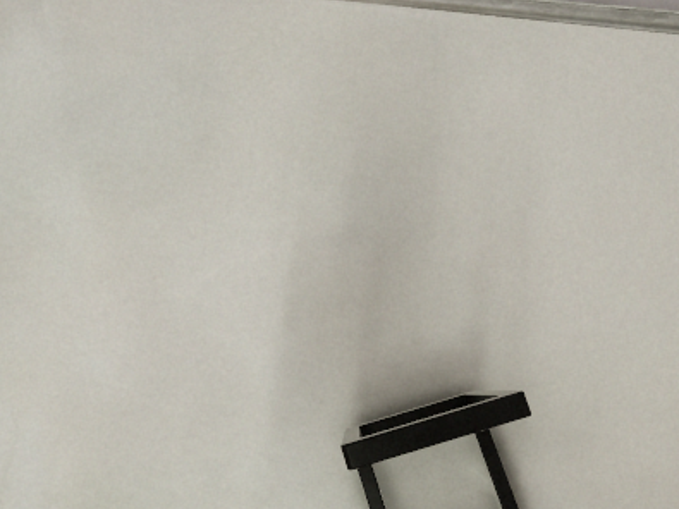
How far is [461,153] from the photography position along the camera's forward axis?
10.93 inches

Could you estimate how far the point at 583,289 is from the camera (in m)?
0.244

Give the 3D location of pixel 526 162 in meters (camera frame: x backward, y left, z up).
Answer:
(-0.274, -0.111, 0.048)

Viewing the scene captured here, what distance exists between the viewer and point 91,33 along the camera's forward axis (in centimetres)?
32.0

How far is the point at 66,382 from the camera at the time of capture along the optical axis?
237 mm

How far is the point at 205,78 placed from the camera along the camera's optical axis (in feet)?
0.998

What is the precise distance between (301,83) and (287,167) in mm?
57

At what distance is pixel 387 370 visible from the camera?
23.2 centimetres

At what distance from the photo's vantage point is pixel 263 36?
31.3cm

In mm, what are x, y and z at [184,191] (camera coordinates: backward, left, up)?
(-276, 91, 31)

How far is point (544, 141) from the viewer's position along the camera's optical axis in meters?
0.278
